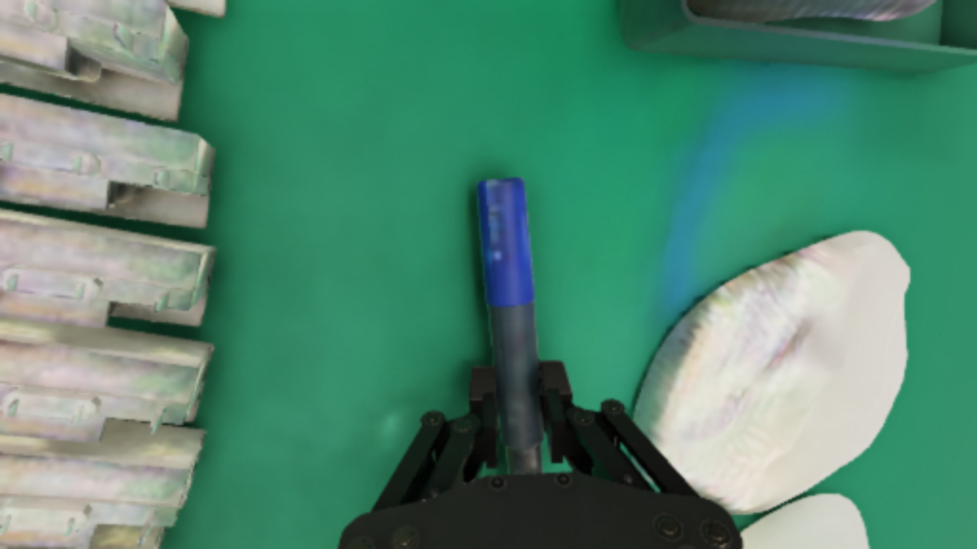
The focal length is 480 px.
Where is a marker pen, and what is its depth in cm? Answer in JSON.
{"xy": [518, 424], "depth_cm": 16.9}
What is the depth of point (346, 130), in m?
0.149
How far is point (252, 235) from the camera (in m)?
0.143
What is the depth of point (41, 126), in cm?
10.2
